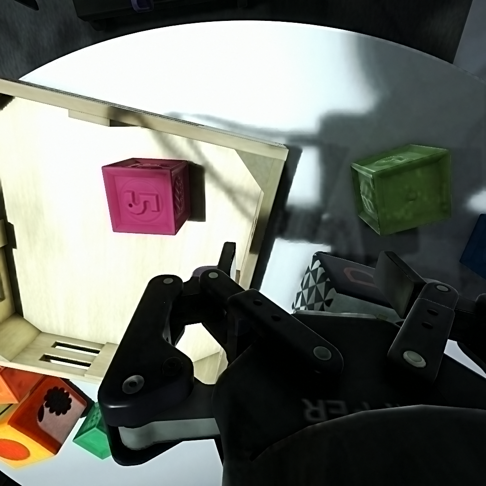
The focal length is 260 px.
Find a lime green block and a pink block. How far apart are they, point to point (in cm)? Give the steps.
Lime green block: pixel (394, 200), depth ≈ 20.4 cm
Pink block: pixel (162, 185), depth ≈ 20.5 cm
Difference across the image ≈ 18.2 cm
Depth difference = 20.5 − 20.4 = 0.1 cm
Straight-line distance = √(difference across the image² + depth difference²) = √(18.2² + 0.1²) = 18.2 cm
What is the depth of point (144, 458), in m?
0.071
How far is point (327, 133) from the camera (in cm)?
23.3
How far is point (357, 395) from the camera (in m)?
0.069
